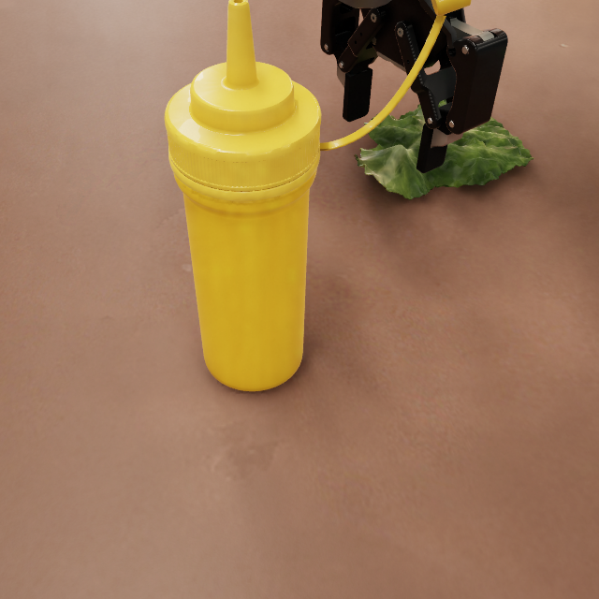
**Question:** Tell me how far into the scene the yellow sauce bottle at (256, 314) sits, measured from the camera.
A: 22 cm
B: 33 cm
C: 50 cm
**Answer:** B

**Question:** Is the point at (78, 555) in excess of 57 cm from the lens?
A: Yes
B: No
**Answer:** B

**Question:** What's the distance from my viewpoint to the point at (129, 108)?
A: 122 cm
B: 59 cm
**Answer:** B

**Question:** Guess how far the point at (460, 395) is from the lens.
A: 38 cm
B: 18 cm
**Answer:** A

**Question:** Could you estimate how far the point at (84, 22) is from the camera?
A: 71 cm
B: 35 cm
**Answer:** A

